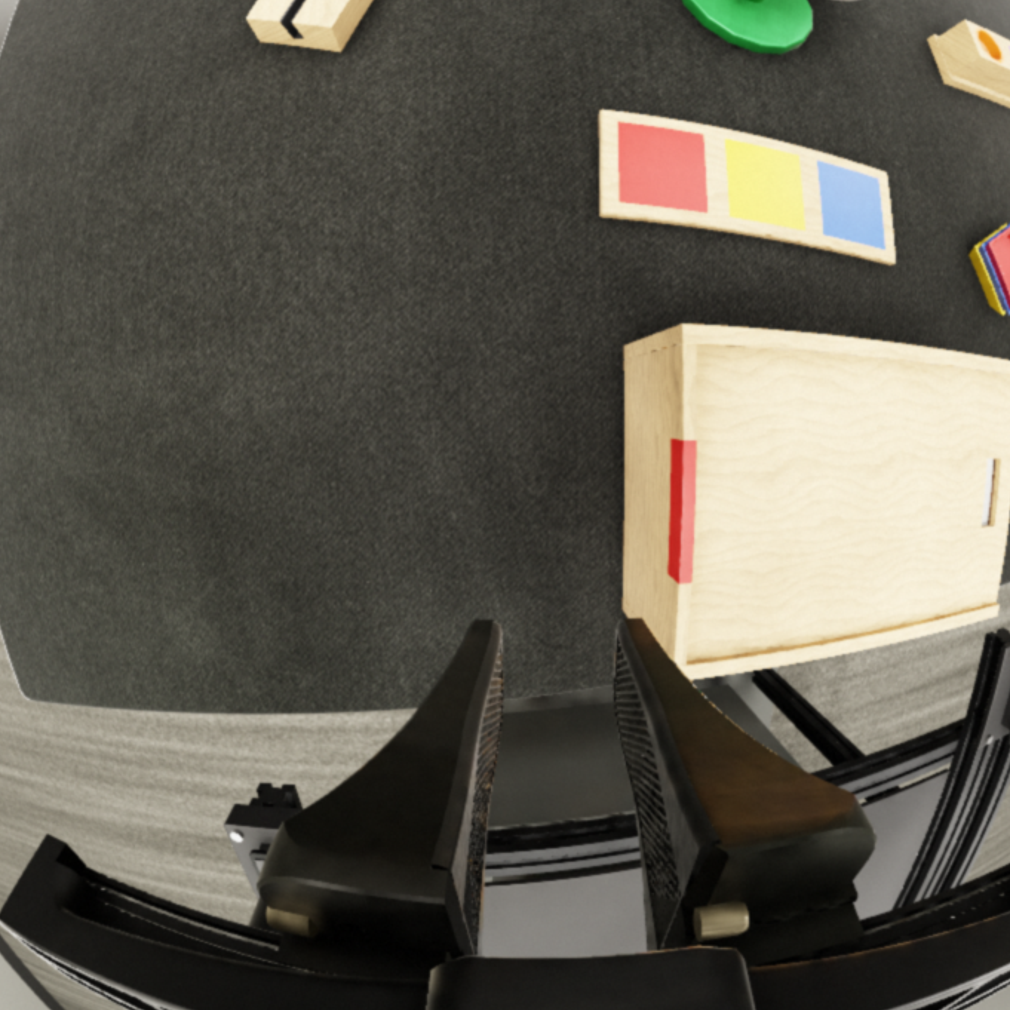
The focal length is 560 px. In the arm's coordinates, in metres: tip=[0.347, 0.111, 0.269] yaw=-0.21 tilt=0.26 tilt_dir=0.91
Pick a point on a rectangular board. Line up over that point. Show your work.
Rectangular board: pixel (675, 153)
Where the gripper would land: (511, 498)
Error right in the image ~ 0.095 m
Error up in the image ~ 0.203 m
Image right, in the arm's axes = (cos(yaw), sin(yaw)) = (cos(-0.21), sin(-0.21)) = (0.978, -0.208)
Image up, in the arm's axes = (-sin(yaw), cos(yaw)) = (0.208, 0.978)
Move = error right * image right + error up * image up = 0.095 * (0.978, -0.208) + 0.203 * (0.208, 0.978) = (0.135, 0.179) m
Target = tip + move = (0.347, 0.111) + (0.135, 0.179) = (0.482, 0.290) m
Length of the move = sqrt(0.135**2 + 0.179**2) = 0.224 m
Lined up to begin with (within 0.02 m)? 0.224 >= 0.02, so no
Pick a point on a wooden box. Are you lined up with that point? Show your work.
Wooden box: pixel (651, 427)
Where the gripper would land: (511, 498)
Error right in the image ~ 0.063 m
Error up in the image ~ 0.041 m
Image right, in the arm's axes = (cos(yaw), sin(yaw)) = (cos(-0.21), sin(-0.21)) = (0.978, -0.208)
Image up, in the arm's axes = (-sin(yaw), cos(yaw)) = (0.208, 0.978)
Move = error right * image right + error up * image up = 0.063 * (0.978, -0.208) + 0.041 * (0.208, 0.978) = (0.070, 0.027) m
Target = tip + move = (0.347, 0.111) + (0.070, 0.027) = (0.417, 0.138) m
Length of the move = sqrt(0.070**2 + 0.027**2) = 0.075 m
Lined up (within 0.02 m)? 0.075 >= 0.02, so no
